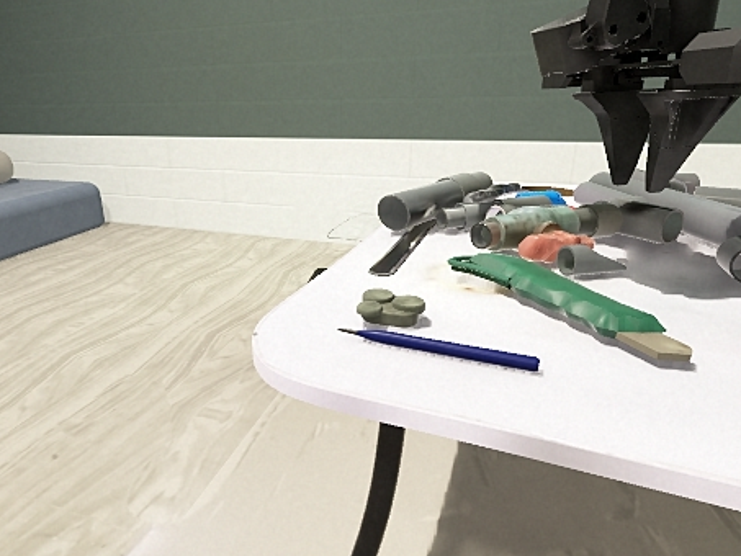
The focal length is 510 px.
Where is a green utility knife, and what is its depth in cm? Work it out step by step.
Location: (548, 288)
Edges: (467, 255), (691, 353)
Size in pixels = √((691 - 467)² + (353 - 255)²) = 244 px
Actual size ≈ 15.8 cm
Distance = focal length · actual size / size in pixels = 510 · 15.8 / 244 = 33.0 cm
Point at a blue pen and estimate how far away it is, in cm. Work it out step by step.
Location: (435, 345)
Edges: (337, 330), (539, 365)
Size in pixels = √((539 - 337)² + (365 - 330)²) = 205 px
Actual size ≈ 10.9 cm
Distance = focal length · actual size / size in pixels = 510 · 10.9 / 205 = 27.1 cm
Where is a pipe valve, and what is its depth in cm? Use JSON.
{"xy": [520, 228], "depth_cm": 42.4}
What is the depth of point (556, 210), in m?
0.45
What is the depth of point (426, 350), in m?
0.28
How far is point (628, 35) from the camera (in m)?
0.30
